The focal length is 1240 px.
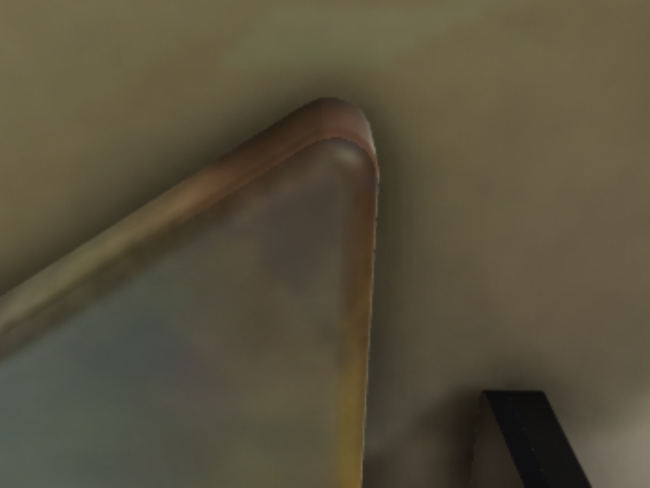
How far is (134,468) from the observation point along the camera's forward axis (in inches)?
5.86

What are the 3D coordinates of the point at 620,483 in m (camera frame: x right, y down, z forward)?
(0.038, 0.031, 0.169)

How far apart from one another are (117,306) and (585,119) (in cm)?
5.8

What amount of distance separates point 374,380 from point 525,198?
0.100 feet

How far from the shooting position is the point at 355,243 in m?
0.137

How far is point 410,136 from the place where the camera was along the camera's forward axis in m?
0.147

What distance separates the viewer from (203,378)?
143mm

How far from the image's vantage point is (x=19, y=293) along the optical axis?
0.151 meters

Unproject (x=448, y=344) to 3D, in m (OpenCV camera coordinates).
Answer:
(0.015, 0.013, 0.159)

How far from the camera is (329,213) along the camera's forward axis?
13.5 cm

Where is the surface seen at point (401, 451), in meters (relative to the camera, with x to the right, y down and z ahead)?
(0.010, 0.027, 0.166)

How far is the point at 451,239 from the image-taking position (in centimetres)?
15.3

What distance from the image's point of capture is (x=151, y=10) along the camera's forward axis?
13.9cm

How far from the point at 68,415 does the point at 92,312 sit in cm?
1.4

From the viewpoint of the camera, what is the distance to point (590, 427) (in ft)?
0.541
